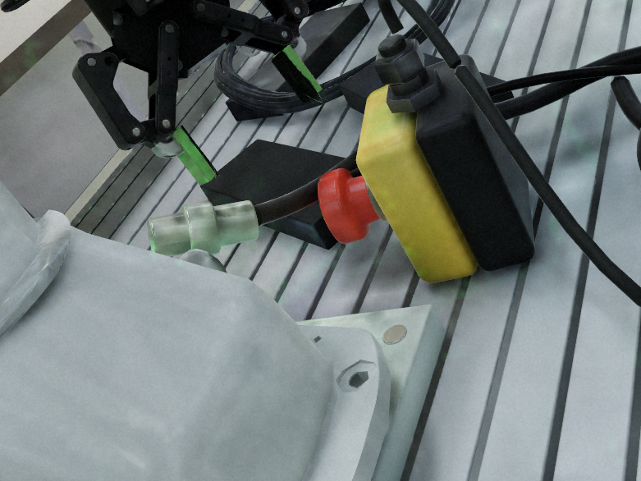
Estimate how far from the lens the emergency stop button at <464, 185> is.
0.401 m
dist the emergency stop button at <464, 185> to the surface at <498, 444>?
0.119 m
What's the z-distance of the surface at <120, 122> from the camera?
0.520 m
